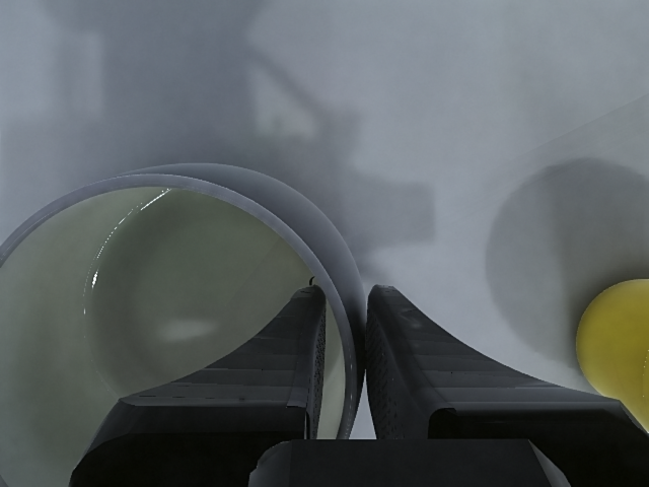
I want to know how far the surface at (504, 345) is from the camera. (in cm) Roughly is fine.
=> It's roughly 20 cm from the lens.
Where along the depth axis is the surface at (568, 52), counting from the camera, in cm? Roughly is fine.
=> The depth is 20 cm.
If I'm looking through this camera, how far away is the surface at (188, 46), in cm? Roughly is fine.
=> The camera is 20 cm from the surface at (188, 46).
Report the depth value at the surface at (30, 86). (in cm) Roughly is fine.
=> Close to 20 cm.
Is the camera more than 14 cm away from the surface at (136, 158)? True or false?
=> true
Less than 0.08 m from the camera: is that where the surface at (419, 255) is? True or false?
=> false
